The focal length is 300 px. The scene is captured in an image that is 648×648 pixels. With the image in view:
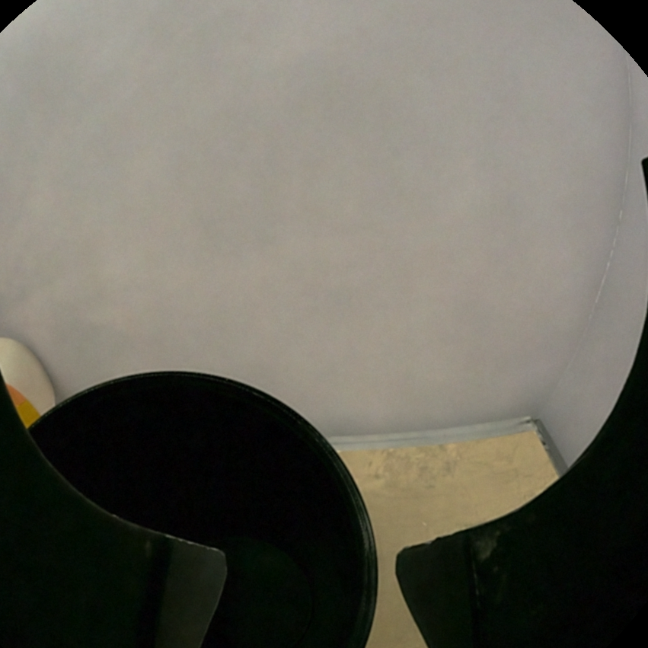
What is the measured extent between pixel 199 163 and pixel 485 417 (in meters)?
0.613

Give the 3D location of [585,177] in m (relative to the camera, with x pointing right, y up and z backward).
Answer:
(0.368, 0.207, -0.267)

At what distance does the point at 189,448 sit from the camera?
0.216 metres

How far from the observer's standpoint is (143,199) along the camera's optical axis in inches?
10.90

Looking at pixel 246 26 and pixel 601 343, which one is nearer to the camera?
pixel 246 26

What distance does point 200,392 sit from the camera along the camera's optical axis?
18.7 cm

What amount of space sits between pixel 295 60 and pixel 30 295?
20.62 inches

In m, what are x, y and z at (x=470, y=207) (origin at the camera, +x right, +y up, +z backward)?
(0.172, 0.136, -0.301)

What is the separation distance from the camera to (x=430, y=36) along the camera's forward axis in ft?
0.641

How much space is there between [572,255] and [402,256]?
0.282 metres

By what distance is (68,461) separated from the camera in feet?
0.486

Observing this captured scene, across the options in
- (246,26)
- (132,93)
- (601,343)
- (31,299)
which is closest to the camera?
(246,26)

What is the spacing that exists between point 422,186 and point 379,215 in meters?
0.059

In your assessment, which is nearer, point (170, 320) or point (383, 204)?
point (383, 204)

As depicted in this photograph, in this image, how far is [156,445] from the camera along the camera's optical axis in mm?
206

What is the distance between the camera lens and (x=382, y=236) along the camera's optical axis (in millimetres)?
319

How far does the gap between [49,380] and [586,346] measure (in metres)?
1.045

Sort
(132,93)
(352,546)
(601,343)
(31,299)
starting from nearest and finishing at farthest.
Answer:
(352,546), (132,93), (31,299), (601,343)

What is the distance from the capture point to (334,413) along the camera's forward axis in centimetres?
46.5

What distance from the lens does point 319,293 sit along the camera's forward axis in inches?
13.90

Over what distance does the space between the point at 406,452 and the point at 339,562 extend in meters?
0.358

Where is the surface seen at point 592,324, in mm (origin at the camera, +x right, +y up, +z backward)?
(486, 8, -386)

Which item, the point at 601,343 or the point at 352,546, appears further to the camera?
the point at 601,343
